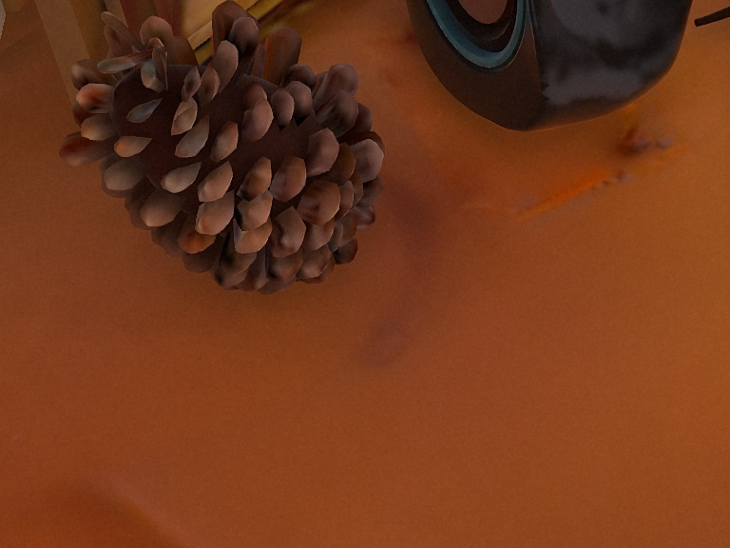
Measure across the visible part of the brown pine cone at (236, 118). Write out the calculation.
Physical size ~ 6.6 cm
Edge pixels: (163, 250), (288, 27)
Size in the image = sqrt((288 - 163)**2 + (250 - 27)**2) = 256 px
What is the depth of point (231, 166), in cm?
51.5
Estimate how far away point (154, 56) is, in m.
0.492
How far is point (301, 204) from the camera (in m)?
0.533
